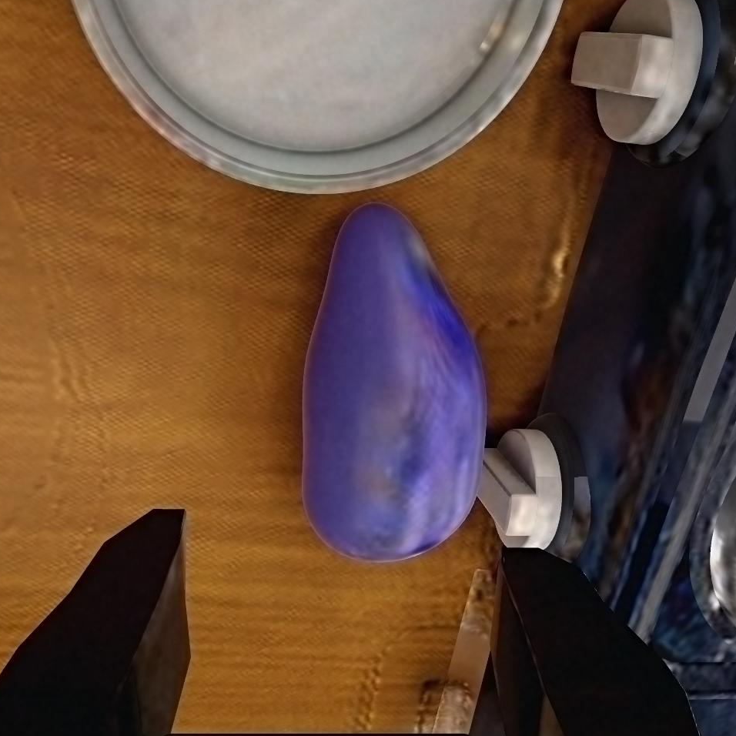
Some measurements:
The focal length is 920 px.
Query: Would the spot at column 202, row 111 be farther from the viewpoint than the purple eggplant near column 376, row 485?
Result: Nope
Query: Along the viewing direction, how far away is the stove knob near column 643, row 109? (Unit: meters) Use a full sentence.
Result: The stove knob near column 643, row 109 lies at roughly 0.167 metres from the camera.
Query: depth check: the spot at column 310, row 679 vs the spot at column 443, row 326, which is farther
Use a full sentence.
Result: In terms of distance to the camera, between the spot at column 310, row 679 and the spot at column 443, row 326 the larger belongs to the spot at column 310, row 679.
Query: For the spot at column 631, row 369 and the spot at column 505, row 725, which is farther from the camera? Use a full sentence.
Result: Checking the spot at column 631, row 369 against the spot at column 505, row 725, the farther from the camera turns out to be the spot at column 631, row 369.
